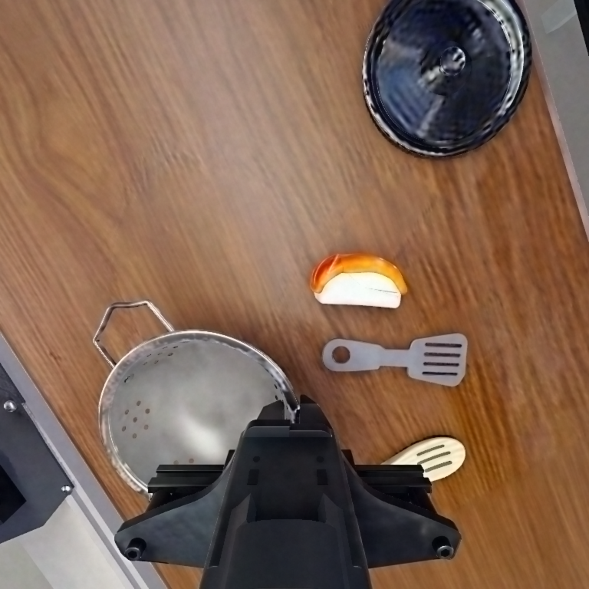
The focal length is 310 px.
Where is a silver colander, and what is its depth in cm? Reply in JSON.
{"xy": [200, 370], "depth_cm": 17.3}
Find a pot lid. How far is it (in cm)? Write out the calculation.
Position in the image: (420, 99)
Edges: (361, 78), (528, 78)
Size in pixels = 528 - 361 = 167 px
True size ≈ 9.8 cm
Depth = focal length × true size / size in pixels = 310 × 9.8 / 167 = 18.2 cm
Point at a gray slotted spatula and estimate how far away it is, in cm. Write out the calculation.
Position in the image: (365, 350)
Edges: (322, 359), (466, 359)
Size in pixels = 466 - 322 = 144 px
True size ≈ 9.9 cm
Depth = focal length × true size / size in pixels = 310 × 9.9 / 144 = 21.3 cm
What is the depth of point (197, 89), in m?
0.189
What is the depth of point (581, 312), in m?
0.211
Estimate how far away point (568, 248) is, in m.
0.204
